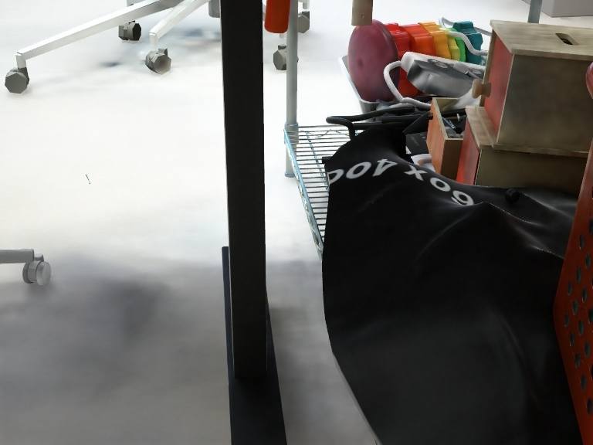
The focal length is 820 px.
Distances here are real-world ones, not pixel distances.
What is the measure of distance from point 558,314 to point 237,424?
0.459 metres

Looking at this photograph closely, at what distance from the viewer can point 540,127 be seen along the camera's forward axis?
898 millimetres

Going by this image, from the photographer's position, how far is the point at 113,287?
1.377 meters

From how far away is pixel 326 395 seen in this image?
44.86 inches

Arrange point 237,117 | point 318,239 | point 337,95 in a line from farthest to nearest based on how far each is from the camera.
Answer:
point 337,95 → point 318,239 → point 237,117

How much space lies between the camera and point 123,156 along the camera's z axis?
185.0cm

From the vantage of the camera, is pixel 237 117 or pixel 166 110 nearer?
pixel 237 117

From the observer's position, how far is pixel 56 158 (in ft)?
6.024

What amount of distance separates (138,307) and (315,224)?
1.036 ft

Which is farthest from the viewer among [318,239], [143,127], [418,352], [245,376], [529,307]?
[143,127]

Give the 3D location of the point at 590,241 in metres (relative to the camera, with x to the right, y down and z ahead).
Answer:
(0.207, 0.013, 0.580)

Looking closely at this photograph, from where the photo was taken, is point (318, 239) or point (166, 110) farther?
point (166, 110)

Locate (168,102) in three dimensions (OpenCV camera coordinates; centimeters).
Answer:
(-33.6, -31.6, 216.0)

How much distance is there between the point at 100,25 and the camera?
7.562 ft

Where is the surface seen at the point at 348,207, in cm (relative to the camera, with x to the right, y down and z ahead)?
(4.9, -1.4, 76.9)

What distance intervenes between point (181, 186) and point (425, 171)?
0.981 meters

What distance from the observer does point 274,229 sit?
1559 mm

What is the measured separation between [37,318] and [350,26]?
1.846 metres

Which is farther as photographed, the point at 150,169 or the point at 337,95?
the point at 337,95

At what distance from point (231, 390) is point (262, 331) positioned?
86mm

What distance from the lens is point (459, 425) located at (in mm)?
573

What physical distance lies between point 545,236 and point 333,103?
143.9 centimetres

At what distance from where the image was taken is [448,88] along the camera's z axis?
1420 mm
